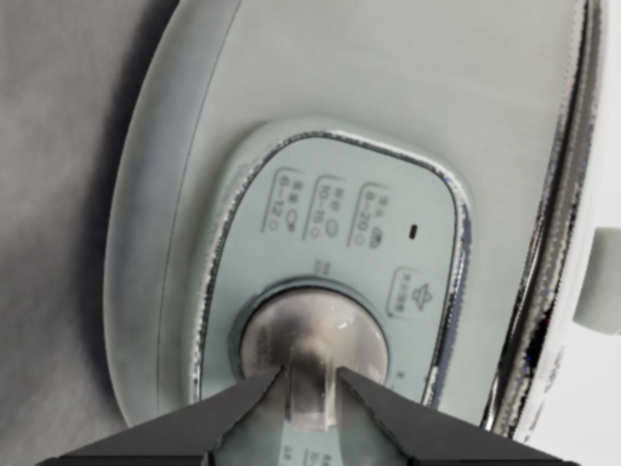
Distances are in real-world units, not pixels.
Query: What distance is there between pixel (51, 375) and pixel (70, 369)?
Result: 0.012 m
Query: is pixel (70, 369) nearer to camera compared to pixel (540, 217)
Answer yes or no.
Result: no
Query: what depth is pixel (313, 295) at
Result: 0.171 m
